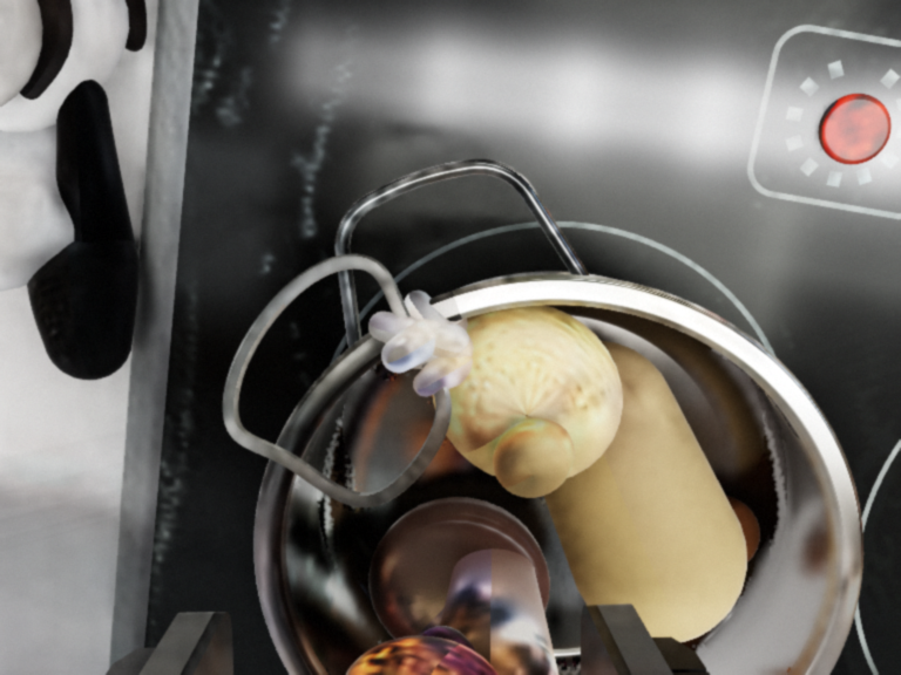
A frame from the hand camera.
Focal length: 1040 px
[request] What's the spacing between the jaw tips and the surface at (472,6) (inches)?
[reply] 4.3
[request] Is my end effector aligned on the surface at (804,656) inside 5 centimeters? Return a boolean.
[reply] false
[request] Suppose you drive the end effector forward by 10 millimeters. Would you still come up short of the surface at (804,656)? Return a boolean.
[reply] true
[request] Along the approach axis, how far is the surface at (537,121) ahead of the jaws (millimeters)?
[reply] 43
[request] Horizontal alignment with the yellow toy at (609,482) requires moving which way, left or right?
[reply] right
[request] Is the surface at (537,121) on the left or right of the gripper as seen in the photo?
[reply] right
